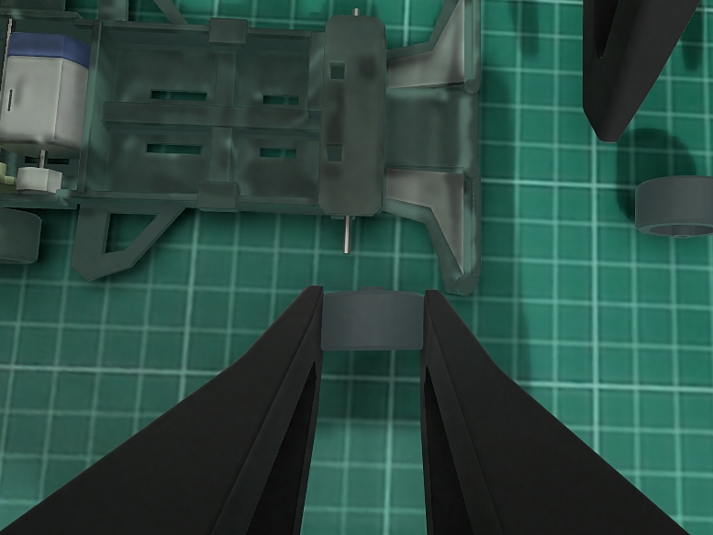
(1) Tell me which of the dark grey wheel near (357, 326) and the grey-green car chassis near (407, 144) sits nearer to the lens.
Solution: Looks like the dark grey wheel.
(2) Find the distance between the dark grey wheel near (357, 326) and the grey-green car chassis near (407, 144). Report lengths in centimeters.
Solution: Just about 5.7 cm.
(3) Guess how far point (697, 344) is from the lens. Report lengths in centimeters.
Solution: Estimated at 14.2 cm.
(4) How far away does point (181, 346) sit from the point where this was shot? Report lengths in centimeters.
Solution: I'd say 14.6 cm.
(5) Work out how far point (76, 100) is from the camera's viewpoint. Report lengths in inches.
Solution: 5.4 in from the camera.
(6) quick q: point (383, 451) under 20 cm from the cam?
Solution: yes
